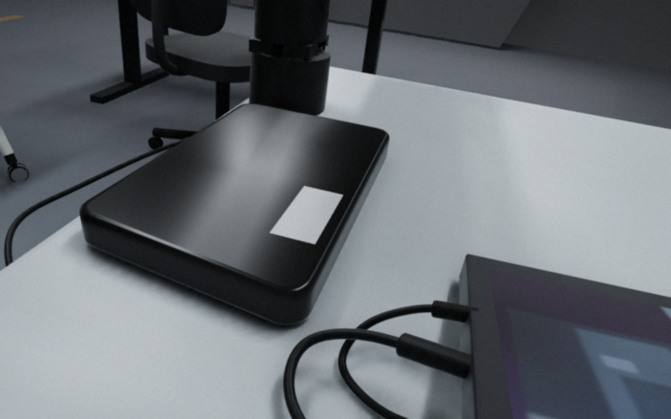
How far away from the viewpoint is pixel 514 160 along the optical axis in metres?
0.404

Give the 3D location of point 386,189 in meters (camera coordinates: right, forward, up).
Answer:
(0.034, 0.343, 0.013)

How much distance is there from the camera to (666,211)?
35.7cm

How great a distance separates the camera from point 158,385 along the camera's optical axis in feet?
0.637

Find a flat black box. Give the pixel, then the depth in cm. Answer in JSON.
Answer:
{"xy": [259, 215], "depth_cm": 26.3}

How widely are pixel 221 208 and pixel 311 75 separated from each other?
0.634 feet

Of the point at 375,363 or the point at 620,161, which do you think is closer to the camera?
the point at 375,363

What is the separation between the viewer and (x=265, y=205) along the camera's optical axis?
0.891 feet

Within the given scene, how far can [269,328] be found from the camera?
0.225 metres

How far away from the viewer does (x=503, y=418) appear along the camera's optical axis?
0.144 metres

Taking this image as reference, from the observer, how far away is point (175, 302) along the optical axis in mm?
233

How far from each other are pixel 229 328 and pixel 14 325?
88mm

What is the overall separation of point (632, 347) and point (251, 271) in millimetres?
154

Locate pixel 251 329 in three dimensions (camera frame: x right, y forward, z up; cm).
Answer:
(-3.6, 22.3, -5.2)

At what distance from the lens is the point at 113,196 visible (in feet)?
0.867

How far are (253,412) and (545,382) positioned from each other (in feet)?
0.334

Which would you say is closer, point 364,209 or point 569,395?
point 569,395

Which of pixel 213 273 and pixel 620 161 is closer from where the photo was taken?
pixel 213 273
